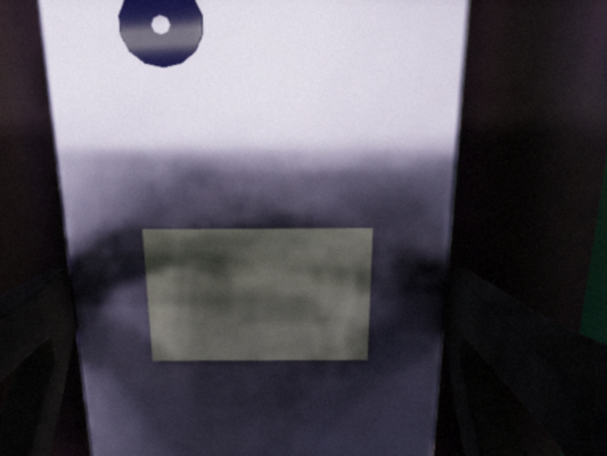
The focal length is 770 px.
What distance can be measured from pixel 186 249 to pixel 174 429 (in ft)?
0.138

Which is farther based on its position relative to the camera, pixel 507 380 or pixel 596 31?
pixel 596 31

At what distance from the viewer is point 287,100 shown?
0.455 ft

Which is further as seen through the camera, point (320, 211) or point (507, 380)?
point (320, 211)

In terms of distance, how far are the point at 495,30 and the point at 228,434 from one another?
9.8cm

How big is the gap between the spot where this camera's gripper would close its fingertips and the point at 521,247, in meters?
0.056

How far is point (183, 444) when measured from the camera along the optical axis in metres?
0.166

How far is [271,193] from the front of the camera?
14.5 centimetres

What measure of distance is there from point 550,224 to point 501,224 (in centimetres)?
1.0

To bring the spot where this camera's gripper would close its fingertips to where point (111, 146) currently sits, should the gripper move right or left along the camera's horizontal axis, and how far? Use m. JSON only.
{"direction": "left", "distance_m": 0.026}

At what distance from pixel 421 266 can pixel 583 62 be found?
0.049 metres

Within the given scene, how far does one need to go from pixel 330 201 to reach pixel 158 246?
0.034 metres

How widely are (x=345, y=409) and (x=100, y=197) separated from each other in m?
0.067

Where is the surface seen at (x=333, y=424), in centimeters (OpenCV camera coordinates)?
(0.6, 4.2, 16.5)

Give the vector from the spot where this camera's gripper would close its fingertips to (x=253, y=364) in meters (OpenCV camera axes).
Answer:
(-0.001, 0.015, 0.005)

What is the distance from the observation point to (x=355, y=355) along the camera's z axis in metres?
0.158

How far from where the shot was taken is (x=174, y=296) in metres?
0.152

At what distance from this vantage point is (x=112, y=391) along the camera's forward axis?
6.31 inches

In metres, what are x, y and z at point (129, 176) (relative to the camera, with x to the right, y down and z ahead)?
(-0.032, -0.010, 0.143)

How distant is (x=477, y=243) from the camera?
162mm

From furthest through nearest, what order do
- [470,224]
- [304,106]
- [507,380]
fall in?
[470,224] → [304,106] → [507,380]

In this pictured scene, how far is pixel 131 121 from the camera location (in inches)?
5.48

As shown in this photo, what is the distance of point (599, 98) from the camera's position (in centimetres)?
15.1

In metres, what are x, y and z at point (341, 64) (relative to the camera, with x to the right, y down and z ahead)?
(0.007, -0.029, 0.136)

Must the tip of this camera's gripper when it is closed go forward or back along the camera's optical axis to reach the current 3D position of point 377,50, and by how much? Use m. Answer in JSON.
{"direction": "back", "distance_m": 0.018}

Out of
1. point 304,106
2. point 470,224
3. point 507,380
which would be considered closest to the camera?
point 507,380
